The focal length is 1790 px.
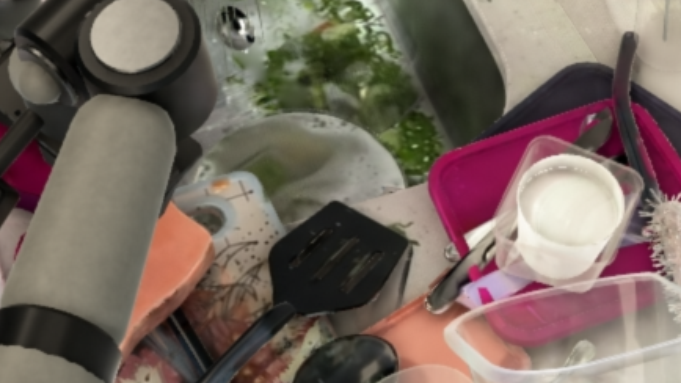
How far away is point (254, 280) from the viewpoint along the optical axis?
1.236 m

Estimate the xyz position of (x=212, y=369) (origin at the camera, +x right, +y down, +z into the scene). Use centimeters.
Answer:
(-8.3, 11.6, 116.7)

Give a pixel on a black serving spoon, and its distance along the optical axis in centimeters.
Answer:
(336, 364), 119.2 centimeters

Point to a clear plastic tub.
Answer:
[655,374]

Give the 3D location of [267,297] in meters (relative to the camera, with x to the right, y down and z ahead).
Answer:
(-0.050, 0.073, 1.228)

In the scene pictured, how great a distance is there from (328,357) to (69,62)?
358 mm

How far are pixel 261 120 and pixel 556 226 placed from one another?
0.364 metres

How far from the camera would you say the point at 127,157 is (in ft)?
2.782

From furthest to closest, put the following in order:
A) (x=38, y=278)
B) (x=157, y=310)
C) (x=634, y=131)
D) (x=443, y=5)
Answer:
1. (x=443, y=5)
2. (x=634, y=131)
3. (x=157, y=310)
4. (x=38, y=278)

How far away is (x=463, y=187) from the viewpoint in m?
1.274

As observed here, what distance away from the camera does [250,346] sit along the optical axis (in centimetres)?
117.6

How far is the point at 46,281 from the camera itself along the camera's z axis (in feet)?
2.664

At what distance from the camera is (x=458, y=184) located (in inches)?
50.22

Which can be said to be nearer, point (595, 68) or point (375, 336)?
point (375, 336)

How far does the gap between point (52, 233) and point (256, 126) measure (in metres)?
0.656

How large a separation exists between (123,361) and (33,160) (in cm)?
17.4

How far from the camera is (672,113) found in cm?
131.9

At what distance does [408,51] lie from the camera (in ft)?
5.219

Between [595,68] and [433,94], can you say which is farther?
[433,94]
